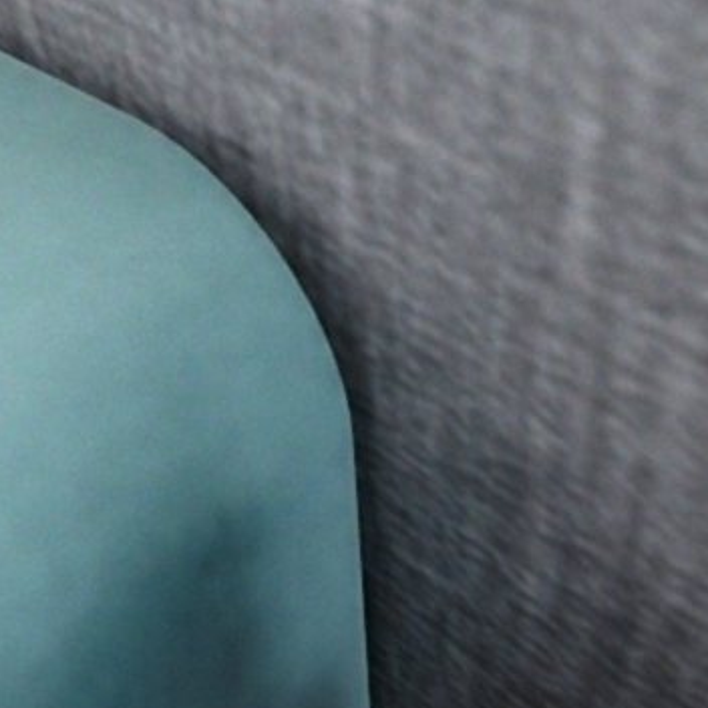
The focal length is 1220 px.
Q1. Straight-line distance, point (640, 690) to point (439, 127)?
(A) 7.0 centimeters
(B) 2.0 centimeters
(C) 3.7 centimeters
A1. A

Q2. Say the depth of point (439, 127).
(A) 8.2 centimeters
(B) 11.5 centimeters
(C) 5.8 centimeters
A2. B

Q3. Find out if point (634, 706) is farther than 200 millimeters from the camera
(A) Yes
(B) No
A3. B

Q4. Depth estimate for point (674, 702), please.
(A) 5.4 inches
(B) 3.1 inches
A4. A

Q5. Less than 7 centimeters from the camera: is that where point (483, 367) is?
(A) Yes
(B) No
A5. B

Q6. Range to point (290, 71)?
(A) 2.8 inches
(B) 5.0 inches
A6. B

